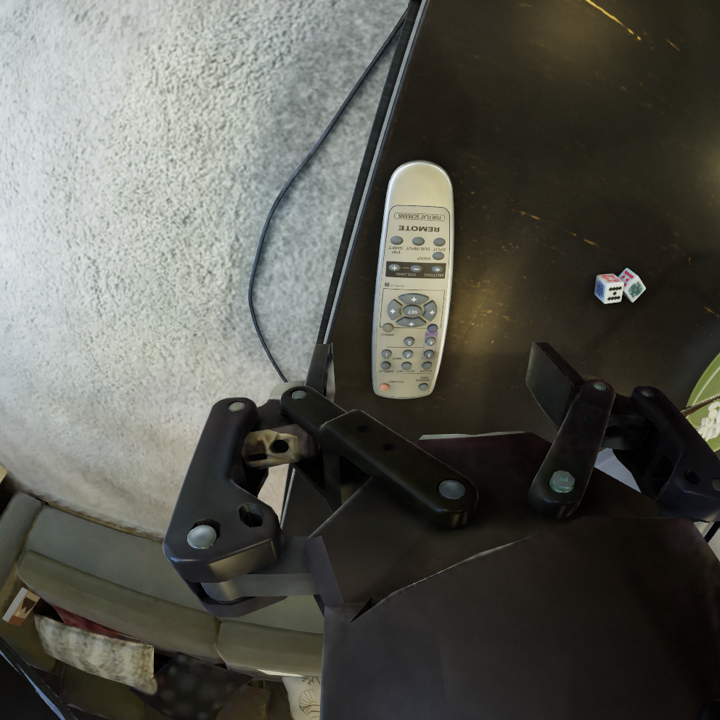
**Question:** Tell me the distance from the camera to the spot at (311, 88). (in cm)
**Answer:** 47.8 centimetres.

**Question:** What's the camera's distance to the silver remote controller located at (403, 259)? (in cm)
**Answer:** 21.0 centimetres.

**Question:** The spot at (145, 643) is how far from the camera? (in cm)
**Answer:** 107.6 centimetres.

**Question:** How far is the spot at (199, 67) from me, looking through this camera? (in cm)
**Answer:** 44.3 centimetres.

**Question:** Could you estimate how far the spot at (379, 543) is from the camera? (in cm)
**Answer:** 6.8 centimetres.

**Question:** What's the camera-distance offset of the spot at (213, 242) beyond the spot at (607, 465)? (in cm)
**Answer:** 29.4 centimetres.

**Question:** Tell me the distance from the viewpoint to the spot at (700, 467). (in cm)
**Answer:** 7.2 centimetres.

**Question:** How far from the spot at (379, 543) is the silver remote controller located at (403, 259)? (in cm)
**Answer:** 17.0 centimetres.

